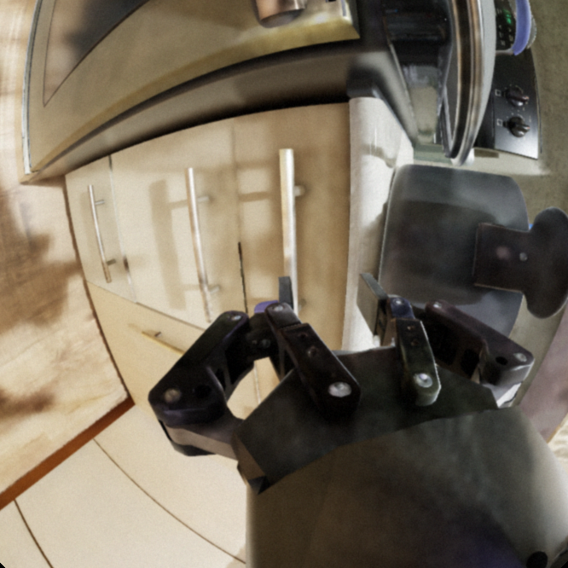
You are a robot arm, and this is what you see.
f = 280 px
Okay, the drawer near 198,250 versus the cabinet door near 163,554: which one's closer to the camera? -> drawer
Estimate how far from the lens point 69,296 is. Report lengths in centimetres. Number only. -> 69.6
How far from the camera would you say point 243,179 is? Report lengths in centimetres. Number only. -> 28.2
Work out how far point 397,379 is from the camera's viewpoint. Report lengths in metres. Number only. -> 0.078
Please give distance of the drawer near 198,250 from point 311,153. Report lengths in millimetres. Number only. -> 172
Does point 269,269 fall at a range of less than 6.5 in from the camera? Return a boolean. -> False
